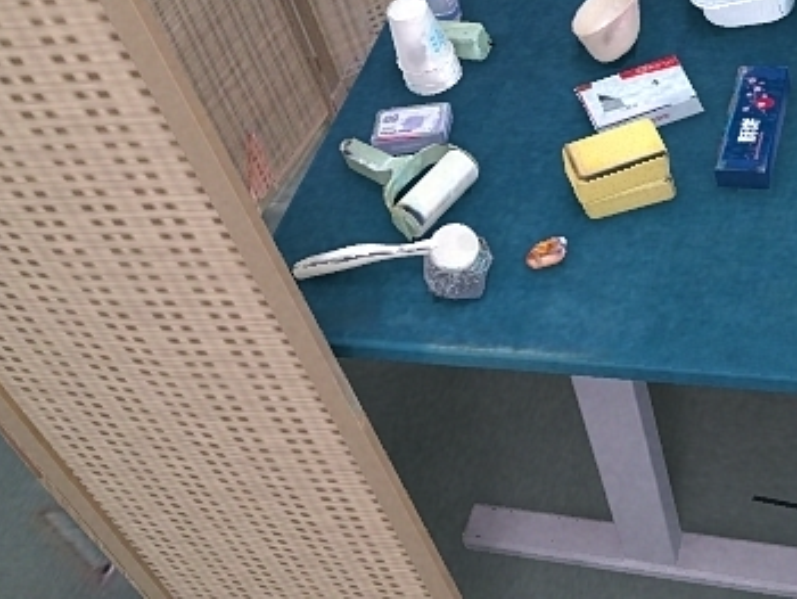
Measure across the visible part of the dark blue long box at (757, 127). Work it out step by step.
True size ≈ 6.2 cm
Edges: (726, 120), (780, 132)
Size in pixels = √((780 − 726)² + (132 − 120)²) = 55 px
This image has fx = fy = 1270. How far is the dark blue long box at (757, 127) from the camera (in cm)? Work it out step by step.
Depth = focal length × true size ÷ size in pixels = 1270 × 6.2 ÷ 55 = 143.2 cm
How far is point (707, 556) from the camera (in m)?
1.857
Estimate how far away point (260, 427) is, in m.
1.376
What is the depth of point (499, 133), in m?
1.516
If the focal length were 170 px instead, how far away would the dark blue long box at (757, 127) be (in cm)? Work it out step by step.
Depth = focal length × true size ÷ size in pixels = 170 × 6.2 ÷ 55 = 19.2 cm
